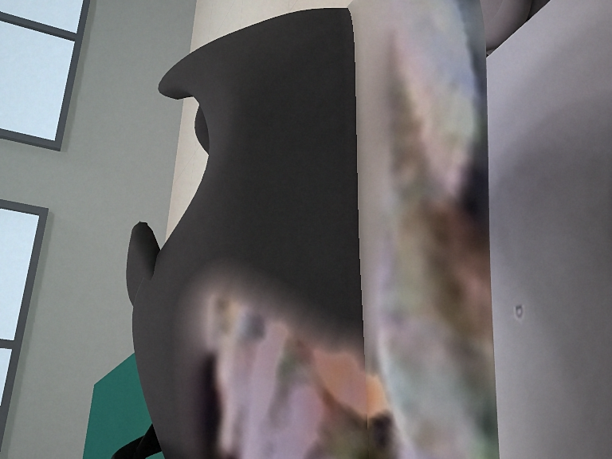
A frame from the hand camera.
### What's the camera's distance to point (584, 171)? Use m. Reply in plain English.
The z-distance from the camera to point (584, 171) is 0.254 m.

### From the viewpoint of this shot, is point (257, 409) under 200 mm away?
yes

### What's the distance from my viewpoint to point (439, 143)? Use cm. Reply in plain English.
Looking through the camera, point (439, 143) is about 18.7 cm away.

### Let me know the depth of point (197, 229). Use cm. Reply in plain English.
Measured from the camera, point (197, 229) is 18.8 cm away.

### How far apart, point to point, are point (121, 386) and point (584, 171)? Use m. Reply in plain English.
The segment joining point (121, 386) and point (584, 171) has a length of 0.991 m.

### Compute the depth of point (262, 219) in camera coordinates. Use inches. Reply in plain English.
The distance between the lens and point (262, 219) is 7.3 in.

